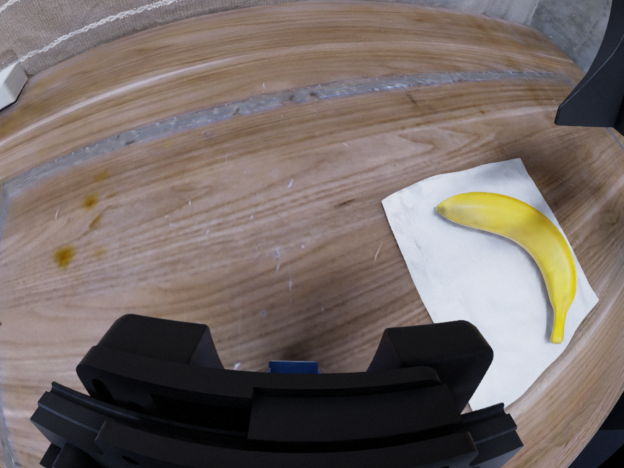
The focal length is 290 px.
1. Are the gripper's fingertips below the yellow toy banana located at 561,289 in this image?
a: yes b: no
a
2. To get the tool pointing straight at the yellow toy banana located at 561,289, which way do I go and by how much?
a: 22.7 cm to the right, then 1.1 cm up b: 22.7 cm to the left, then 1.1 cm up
a
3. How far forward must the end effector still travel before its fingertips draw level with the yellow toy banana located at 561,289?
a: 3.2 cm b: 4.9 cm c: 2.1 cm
a
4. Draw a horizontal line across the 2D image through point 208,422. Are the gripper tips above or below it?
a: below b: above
b
